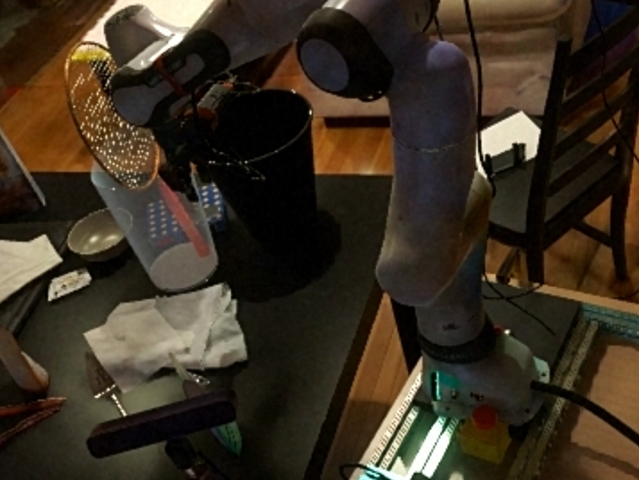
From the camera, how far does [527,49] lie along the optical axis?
297.5 cm

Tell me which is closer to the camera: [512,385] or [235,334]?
[512,385]

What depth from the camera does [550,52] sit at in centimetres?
295.7

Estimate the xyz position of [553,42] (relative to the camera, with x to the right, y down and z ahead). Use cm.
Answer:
(85.3, -71.4, 292.7)

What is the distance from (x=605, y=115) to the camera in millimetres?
1986

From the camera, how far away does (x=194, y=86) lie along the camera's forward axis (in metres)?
1.120

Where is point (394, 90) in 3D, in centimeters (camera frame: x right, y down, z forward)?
(9.1, -17.8, 97.0)

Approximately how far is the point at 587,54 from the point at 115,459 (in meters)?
1.294

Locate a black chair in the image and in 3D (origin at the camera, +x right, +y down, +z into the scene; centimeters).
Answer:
(562, 197), at (67.1, -11.4, 218.3)

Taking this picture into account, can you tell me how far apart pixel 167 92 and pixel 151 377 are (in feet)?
2.266

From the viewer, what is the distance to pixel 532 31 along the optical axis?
9.595 ft

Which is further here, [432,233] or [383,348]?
[383,348]

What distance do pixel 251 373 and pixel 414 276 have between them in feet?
1.956

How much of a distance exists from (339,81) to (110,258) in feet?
3.729

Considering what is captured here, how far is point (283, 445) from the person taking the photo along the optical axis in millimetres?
1413

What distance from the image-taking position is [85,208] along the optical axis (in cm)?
213.7

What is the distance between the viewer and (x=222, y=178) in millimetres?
1682

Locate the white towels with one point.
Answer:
[221,321]

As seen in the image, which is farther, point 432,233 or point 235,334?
point 235,334
